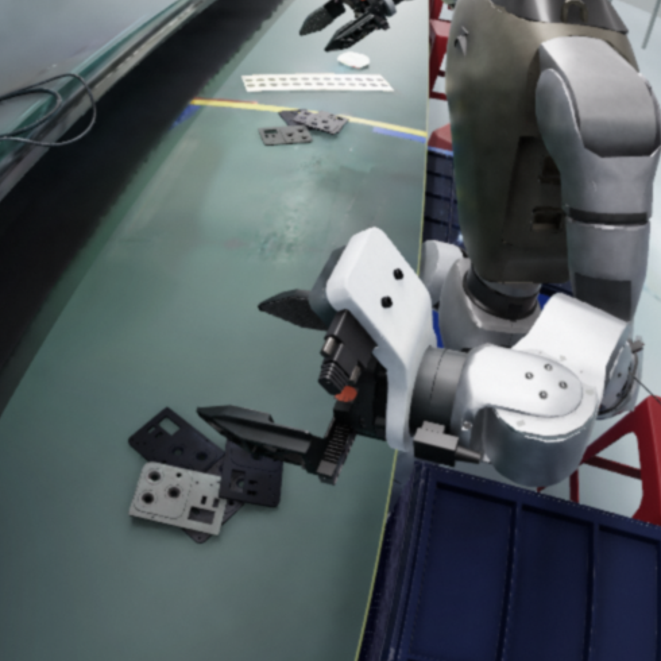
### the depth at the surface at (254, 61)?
108.5 centimeters

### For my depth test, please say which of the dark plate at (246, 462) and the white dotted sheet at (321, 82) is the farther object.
the white dotted sheet

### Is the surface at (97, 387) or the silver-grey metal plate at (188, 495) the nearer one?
the silver-grey metal plate at (188, 495)

